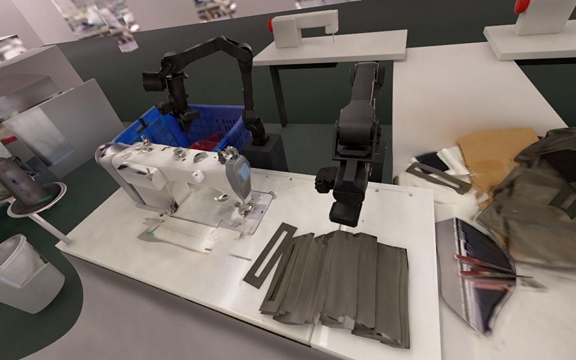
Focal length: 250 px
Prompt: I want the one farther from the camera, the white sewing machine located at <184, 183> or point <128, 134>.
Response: Point <128, 134>.

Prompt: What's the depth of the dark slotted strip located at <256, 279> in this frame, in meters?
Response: 0.64 metres.

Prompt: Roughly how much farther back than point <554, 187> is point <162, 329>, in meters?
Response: 0.11 metres.

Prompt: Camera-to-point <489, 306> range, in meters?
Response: 0.56 metres.

